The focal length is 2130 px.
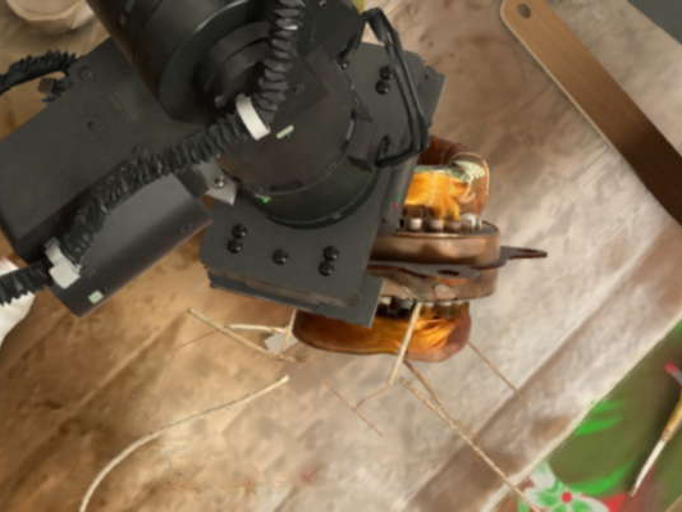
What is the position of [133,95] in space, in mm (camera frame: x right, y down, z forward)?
(-69, -54, 710)

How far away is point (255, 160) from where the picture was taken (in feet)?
2.417

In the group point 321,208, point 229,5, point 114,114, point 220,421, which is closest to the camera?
point 229,5

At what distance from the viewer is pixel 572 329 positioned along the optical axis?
1009mm

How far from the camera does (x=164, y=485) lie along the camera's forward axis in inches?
41.30

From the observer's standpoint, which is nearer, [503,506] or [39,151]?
[39,151]

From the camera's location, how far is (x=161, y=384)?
106.8cm

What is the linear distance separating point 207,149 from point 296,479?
40.3 centimetres

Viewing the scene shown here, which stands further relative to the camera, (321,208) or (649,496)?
(649,496)

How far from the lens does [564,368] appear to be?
100.4 centimetres

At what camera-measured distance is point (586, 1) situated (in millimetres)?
1064

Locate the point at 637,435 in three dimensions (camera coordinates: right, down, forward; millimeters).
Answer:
(137, 83, 986)

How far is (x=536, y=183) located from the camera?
40.94 inches

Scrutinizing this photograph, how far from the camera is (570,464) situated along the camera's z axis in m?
0.991

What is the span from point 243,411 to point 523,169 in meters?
0.182

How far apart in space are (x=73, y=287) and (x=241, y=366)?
334mm

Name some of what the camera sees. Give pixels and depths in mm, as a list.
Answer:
- flat brown strip (564,58): 1054 mm
- brown motor stator (444,261): 902 mm

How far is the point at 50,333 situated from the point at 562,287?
269mm
